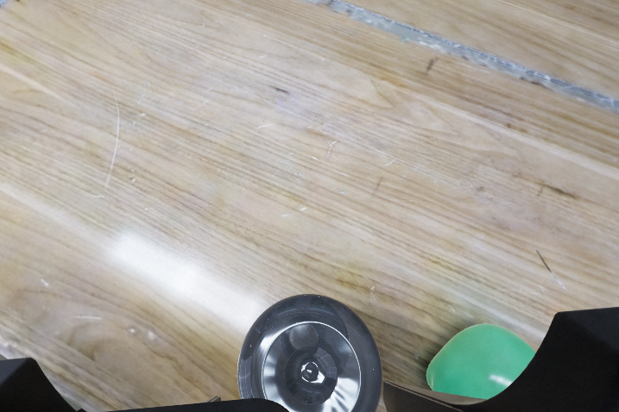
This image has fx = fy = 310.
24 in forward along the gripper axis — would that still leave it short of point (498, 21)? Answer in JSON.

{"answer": false}

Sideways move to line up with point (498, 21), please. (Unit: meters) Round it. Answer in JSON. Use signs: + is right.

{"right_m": 0.25}

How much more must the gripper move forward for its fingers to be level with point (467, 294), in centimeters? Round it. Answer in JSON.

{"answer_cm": 12}

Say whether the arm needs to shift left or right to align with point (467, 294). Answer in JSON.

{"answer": "right"}

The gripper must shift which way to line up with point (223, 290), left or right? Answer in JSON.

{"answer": "left"}

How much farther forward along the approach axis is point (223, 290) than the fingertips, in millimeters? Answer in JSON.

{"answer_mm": 127}

